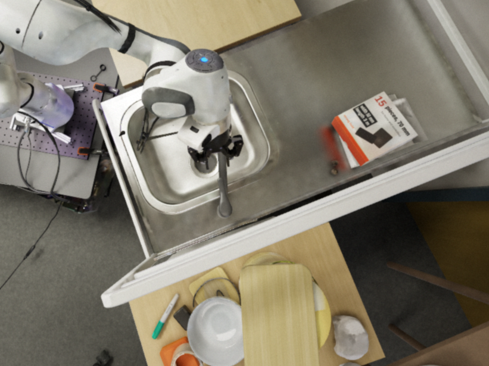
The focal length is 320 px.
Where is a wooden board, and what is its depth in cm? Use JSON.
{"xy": [276, 337], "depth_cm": 65.4}
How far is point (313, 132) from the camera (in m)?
1.015
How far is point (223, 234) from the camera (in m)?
1.872
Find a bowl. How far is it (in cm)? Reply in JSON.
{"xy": [223, 331], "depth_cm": 90.8}
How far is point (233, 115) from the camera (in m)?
1.186
